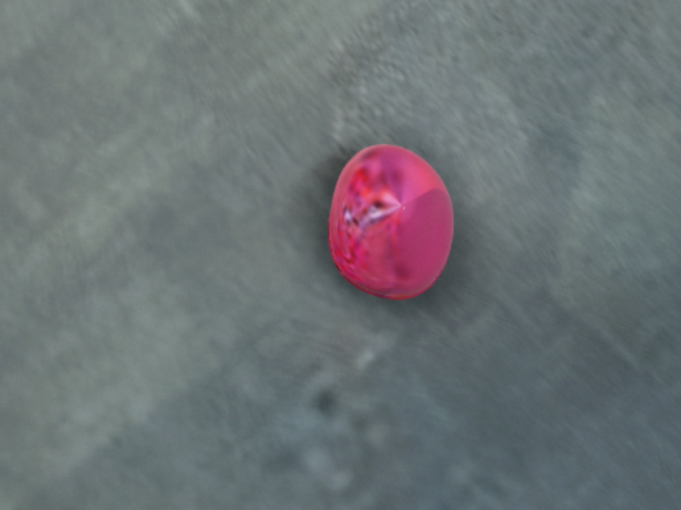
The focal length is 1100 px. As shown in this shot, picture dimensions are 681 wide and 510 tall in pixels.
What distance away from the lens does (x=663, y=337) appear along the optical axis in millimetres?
299

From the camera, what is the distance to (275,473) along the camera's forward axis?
0.967ft

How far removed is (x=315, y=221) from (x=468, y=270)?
0.045 meters

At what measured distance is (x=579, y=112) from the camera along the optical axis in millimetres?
311

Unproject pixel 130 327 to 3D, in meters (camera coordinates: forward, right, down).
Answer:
(0.302, -0.058, 0.020)

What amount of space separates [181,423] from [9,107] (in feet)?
0.338

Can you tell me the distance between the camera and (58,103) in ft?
1.030

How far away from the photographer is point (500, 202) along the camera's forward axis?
30.7 centimetres

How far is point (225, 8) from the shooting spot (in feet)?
1.044

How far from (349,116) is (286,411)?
0.085 m

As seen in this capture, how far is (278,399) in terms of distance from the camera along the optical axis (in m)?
0.298

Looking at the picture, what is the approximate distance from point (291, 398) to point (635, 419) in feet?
0.305

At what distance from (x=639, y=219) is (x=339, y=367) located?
9.3 centimetres

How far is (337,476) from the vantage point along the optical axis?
0.294 metres

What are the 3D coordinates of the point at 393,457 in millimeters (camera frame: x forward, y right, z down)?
(295, 14, 55)

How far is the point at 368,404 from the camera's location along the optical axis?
29.7 centimetres

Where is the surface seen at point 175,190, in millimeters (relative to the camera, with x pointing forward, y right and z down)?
(309, -46, -18)
